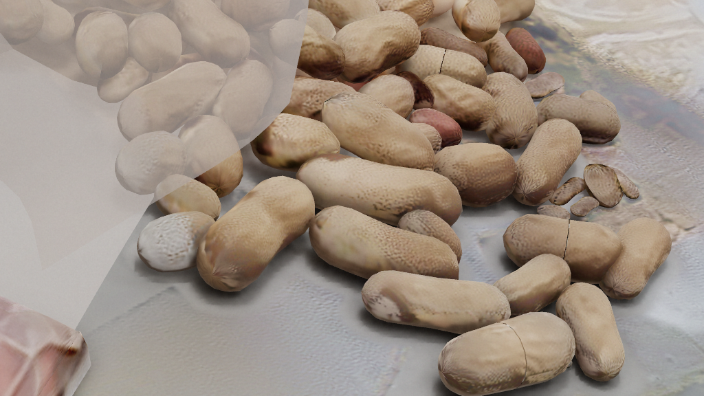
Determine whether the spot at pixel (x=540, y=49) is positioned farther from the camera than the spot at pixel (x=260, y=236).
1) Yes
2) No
1) Yes
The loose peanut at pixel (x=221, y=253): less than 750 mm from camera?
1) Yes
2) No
1) Yes
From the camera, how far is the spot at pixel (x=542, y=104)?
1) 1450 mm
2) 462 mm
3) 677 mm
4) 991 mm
3) 677 mm
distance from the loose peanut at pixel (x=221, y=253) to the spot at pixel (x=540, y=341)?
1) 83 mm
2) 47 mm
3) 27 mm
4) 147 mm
1) 83 mm
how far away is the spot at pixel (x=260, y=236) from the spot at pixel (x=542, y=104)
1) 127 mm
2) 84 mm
1) 127 mm
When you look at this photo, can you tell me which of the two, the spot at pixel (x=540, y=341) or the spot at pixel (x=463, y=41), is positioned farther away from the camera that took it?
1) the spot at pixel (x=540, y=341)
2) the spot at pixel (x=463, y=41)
2) the spot at pixel (x=463, y=41)
